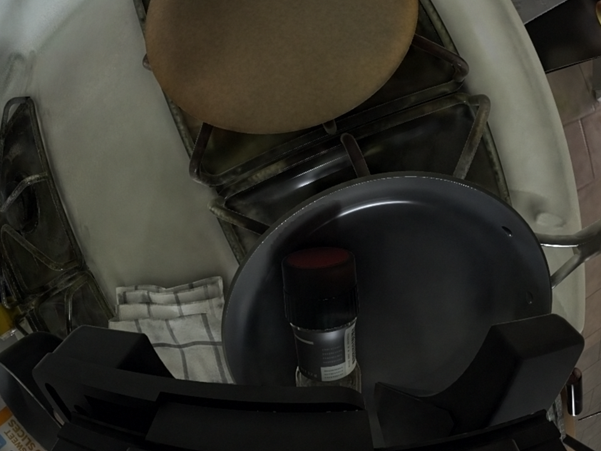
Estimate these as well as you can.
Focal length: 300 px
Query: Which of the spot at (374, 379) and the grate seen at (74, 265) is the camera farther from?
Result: The grate seen at (74, 265)
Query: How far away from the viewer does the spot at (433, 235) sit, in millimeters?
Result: 176mm
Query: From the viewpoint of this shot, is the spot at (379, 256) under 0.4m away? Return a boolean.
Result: True
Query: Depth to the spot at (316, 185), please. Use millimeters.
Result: 232mm
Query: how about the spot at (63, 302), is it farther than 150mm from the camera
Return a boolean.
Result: True
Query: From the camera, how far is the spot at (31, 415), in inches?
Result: 8.9in
